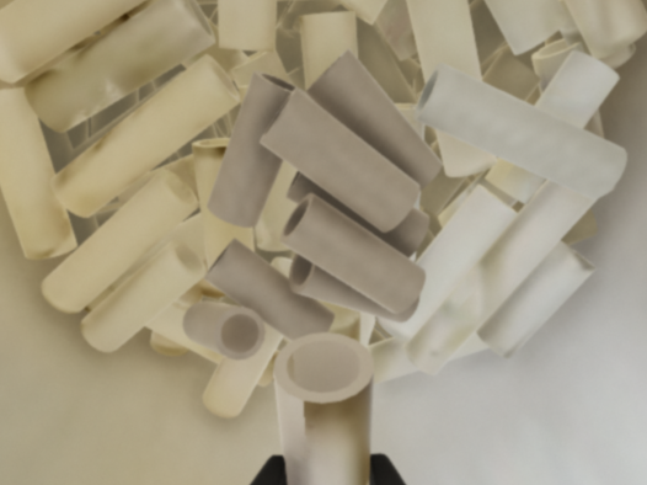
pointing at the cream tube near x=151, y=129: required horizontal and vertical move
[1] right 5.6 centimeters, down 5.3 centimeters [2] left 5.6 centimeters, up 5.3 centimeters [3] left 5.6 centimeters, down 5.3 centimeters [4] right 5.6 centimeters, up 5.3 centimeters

2

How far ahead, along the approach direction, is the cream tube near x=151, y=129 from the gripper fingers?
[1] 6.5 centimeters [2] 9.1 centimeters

2

